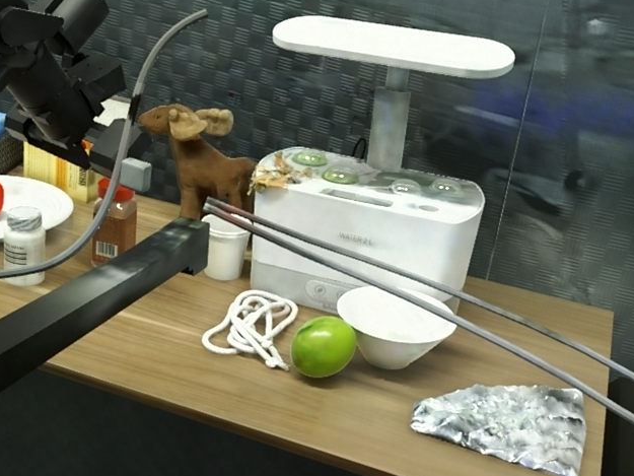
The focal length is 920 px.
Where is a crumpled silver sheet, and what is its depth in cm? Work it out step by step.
Position in the image: (547, 423)
Edges: (445, 394), (585, 439)
Size in the image = sqrt((585 - 445)^2 + (439 - 394)^2) = 147 px
True size ≈ 13.4 cm
Distance from the camera = focal length * true size / size in the image = 920 * 13.4 / 147 = 83.9 cm
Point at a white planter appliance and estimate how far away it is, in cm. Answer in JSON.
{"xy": [368, 220], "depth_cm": 99.5}
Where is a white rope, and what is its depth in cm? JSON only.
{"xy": [273, 299], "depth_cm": 105.7}
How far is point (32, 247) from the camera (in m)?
1.036
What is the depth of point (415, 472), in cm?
80.3
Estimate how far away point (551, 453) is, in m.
0.830
